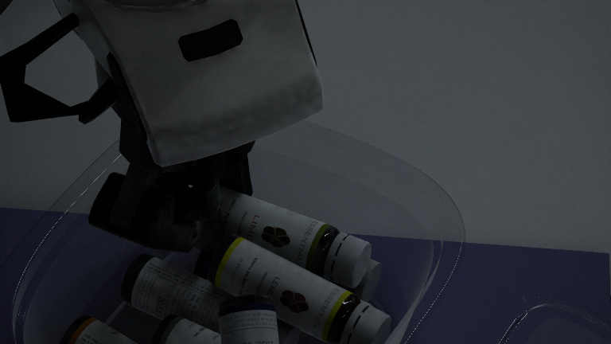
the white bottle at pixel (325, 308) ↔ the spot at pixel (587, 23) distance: 11 in
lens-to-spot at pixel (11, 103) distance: 32 in
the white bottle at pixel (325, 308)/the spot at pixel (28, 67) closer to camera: the white bottle at pixel (325, 308)
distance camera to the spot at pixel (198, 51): 30 in
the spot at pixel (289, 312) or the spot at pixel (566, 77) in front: the spot at pixel (289, 312)
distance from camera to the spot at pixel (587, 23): 44 in
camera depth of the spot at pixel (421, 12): 44 in
